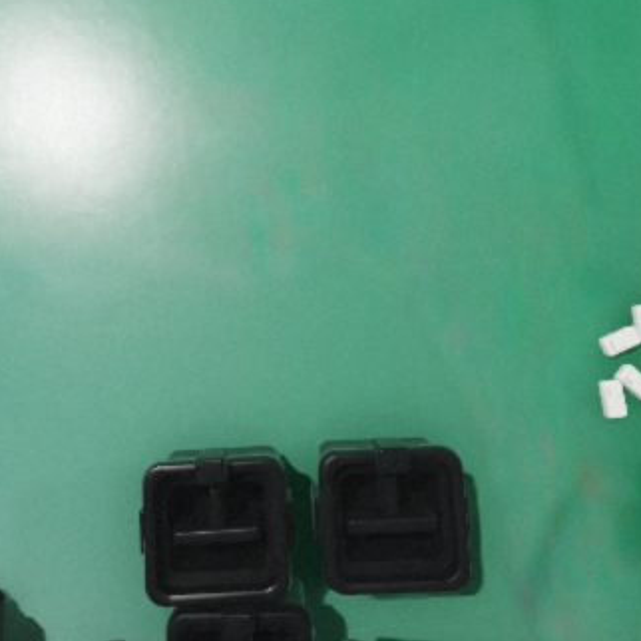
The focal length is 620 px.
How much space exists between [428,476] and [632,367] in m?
0.058

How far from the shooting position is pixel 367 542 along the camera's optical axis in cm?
14.8

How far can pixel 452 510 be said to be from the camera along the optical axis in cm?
13.6

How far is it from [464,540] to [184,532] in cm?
5.8

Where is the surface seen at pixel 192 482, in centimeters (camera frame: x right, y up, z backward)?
(-2.8, -3.5, -13.5)

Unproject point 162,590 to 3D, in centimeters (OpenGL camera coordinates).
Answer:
(-3.3, -5.5, -13.1)

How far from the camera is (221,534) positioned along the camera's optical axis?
0.134 metres

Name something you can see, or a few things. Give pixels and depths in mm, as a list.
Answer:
- black box (200,510): 147 mm

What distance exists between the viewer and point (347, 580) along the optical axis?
5.29 inches

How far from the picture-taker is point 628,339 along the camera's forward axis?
160mm

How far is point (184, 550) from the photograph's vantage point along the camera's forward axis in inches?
5.74

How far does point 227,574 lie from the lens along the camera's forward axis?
13.5 centimetres

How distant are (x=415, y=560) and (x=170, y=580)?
5.1 cm

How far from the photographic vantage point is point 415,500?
150mm

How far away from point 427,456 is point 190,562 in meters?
0.057
